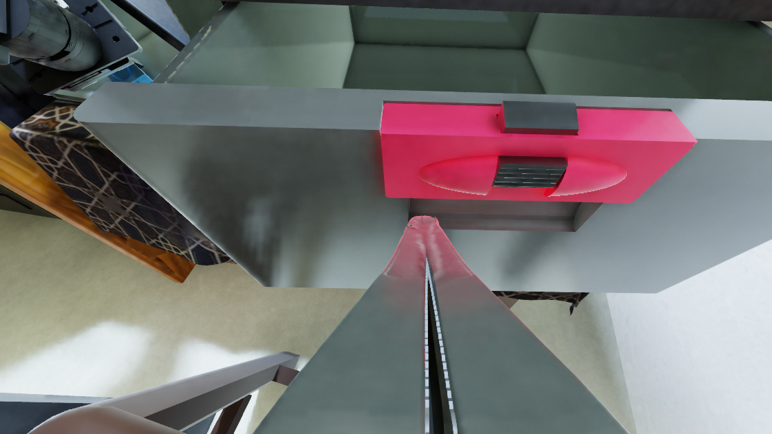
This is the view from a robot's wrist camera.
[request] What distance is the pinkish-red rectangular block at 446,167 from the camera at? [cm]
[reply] 10.0 centimetres.
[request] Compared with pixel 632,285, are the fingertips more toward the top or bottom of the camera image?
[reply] Top.
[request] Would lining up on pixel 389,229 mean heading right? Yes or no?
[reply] No.
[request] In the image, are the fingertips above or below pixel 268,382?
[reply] Above.
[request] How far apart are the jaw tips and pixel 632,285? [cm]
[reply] 19.1 centimetres.
